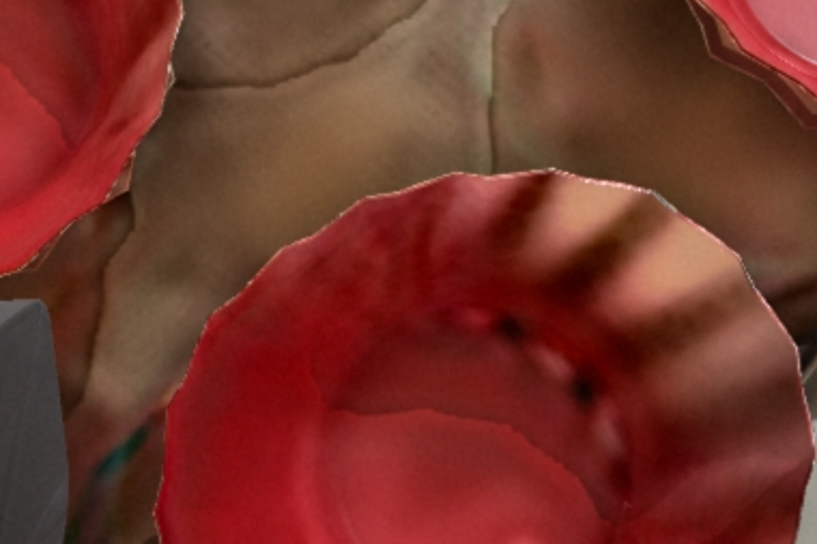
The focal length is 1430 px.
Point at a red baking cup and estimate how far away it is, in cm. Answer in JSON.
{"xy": [626, 433], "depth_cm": 11.2}
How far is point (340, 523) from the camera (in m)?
0.111
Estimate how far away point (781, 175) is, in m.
0.118
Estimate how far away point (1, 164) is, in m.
0.115
